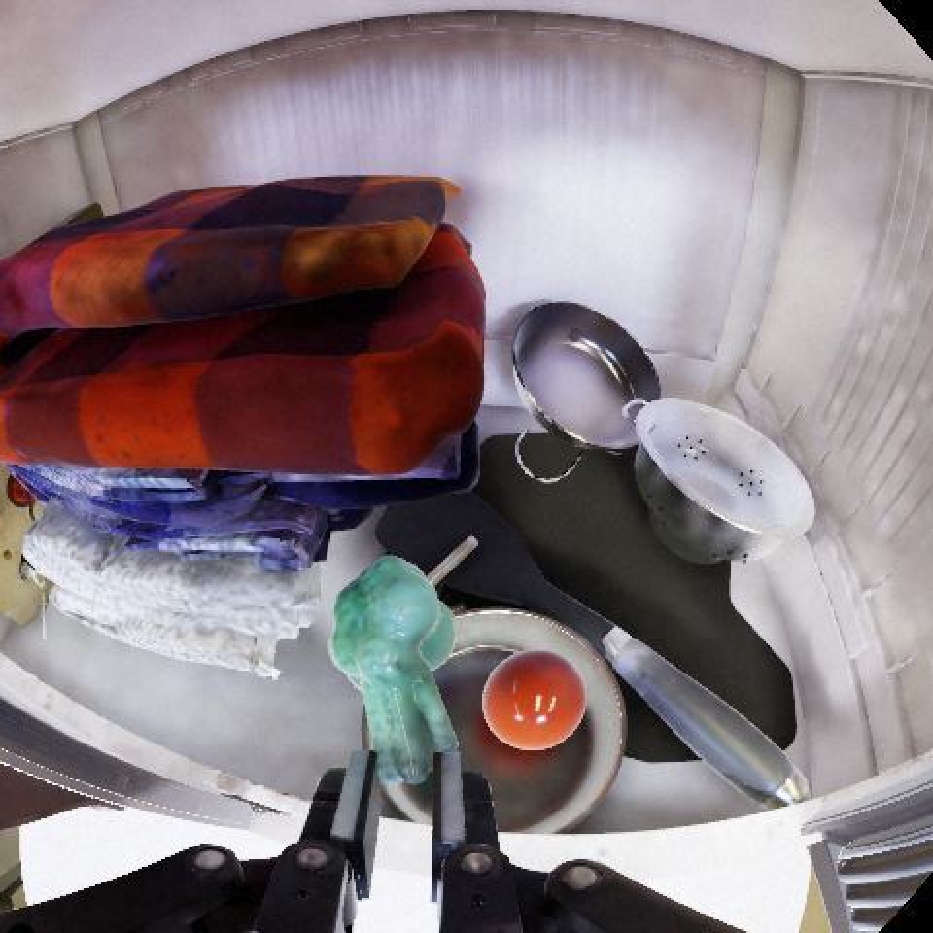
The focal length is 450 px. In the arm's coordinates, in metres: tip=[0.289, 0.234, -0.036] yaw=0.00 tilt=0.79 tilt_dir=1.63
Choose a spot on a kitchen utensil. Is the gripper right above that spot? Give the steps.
Kitchen utensil: at (634, 661)
Where the gripper would land: (417, 799)
Error right in the picture ≈ 0.082 m
Error up in the picture ≈ 0.040 m
Picture right, in the arm's axes = (cos(yaw), sin(yaw)) = (cos(0.00), sin(0.00)) = (1.000, 0.000)
Picture up, in the arm's axes = (-sin(yaw), cos(yaw)) = (0.000, 1.000)
Move = error right × picture right + error up × picture up = 0.082 × (1.000, 0.000) + 0.040 × (0.000, 1.000) = (0.082, 0.040) m
Target = tip + move = (0.289, 0.234) + (0.082, 0.040) = (0.371, 0.274) m
Length of the move = √(0.082² + 0.040²) = 0.091 m
Lined up (within 0.02 m)? 0.091 ≥ 0.02, so no
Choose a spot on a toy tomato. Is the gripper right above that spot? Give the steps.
Toy tomato: at (533, 710)
Where the gripper would land: (417, 799)
Error right in the picture ≈ 0.040 m
Error up in the picture ≈ 0.024 m
Picture right, in the arm's axes = (cos(yaw), sin(yaw)) = (cos(0.00), sin(0.00)) = (1.000, 0.000)
Picture up, in the arm's axes = (-sin(yaw), cos(yaw)) = (0.000, 1.000)
Move = error right × picture right + error up × picture up = 0.040 × (1.000, 0.000) + 0.024 × (0.000, 1.000) = (0.040, 0.024) m
Target = tip + move = (0.289, 0.234) + (0.040, 0.024) = (0.329, 0.258) m
Length of the move = √(0.040² + 0.024²) = 0.047 m
Lined up (within 0.02 m)? 0.047 ≥ 0.02, so no
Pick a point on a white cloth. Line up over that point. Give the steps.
White cloth: at (175, 609)
Where the gripper would land: (417, 799)
Error right in the picture ≈ -0.087 m
Error up in the picture ≈ 0.054 m
Picture right, in the arm's axes = (cos(yaw), sin(yaw)) = (cos(0.00), sin(0.00)) = (1.000, 0.000)
Picture up, in the arm's axes = (-sin(yaw), cos(yaw)) = (0.000, 1.000)
Move = error right × picture right + error up × picture up = -0.087 × (1.000, 0.000) + 0.054 × (0.000, 1.000) = (-0.087, 0.054) m
Target = tip + move = (0.289, 0.234) + (-0.087, 0.054) = (0.202, 0.288) m
Length of the move = √((-0.087)² + 0.054²) = 0.102 m
Lined up before moving (within 0.02 m)? 0.102 ≥ 0.02, so no
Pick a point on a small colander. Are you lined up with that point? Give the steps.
Small colander: at (689, 469)
Where the gripper would land: (417, 799)
Error right in the picture ≈ 0.150 m
Error up in the picture ≈ 0.143 m
Picture right, in the arm's axes = (cos(yaw), sin(yaw)) = (cos(0.00), sin(0.00)) = (1.000, 0.000)
Picture up, in the arm's axes = (-sin(yaw), cos(yaw)) = (0.000, 1.000)
Move = error right × picture right + error up × picture up = 0.150 × (1.000, 0.000) + 0.143 × (0.000, 1.000) = (0.150, 0.143) m
Target = tip + move = (0.289, 0.234) + (0.150, 0.143) = (0.439, 0.377) m
Length of the move = √(0.150² + 0.143²) = 0.207 m
Lined up (within 0.02 m)? 0.207 ≥ 0.02, so no
